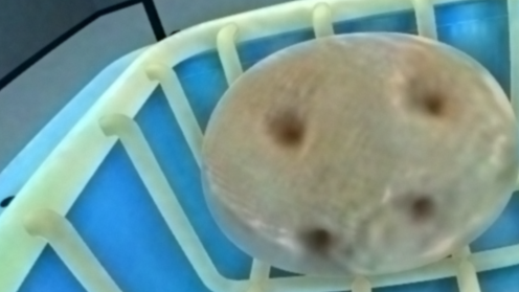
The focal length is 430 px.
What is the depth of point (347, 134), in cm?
7.8
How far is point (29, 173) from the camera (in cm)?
8.7
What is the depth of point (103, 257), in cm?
8.6
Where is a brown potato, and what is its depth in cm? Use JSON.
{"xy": [354, 140], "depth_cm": 7.7}
